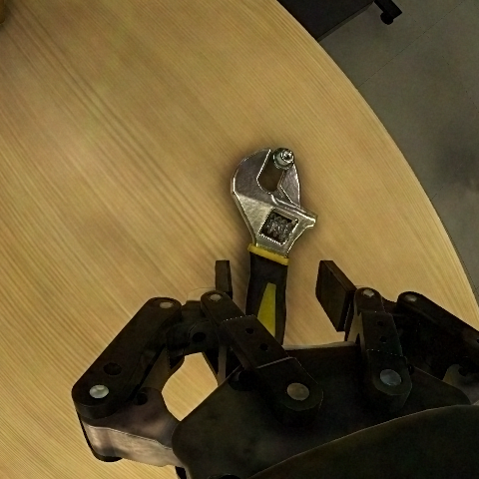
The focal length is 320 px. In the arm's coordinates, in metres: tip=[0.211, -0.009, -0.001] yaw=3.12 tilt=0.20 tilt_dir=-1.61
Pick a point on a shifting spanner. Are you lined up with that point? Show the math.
Shifting spanner: at (264, 246)
Where the gripper would land: (265, 266)
Gap right in the picture ≈ 0.000 m
Gap up in the picture ≈ 0.011 m
Picture right, in the arm's axes = (cos(yaw), sin(yaw)) = (cos(3.12), sin(3.12)) = (-1.000, 0.022)
Picture up, in the arm's axes = (-sin(yaw), cos(yaw)) = (-0.022, -1.000)
Move = gap right × picture right + gap up × picture up = 0.000 × (-1.000, 0.022) + 0.011 × (-0.022, -1.000) = (0.000, -0.011) m
New position = tip + move = (0.211, -0.009) + (0.000, -0.011) = (0.211, -0.020) m
Distance to move = √(0.000² + (-0.011)²) = 0.011 m
Lined up (within 0.02 m)? 0.011 < 0.02, so yes
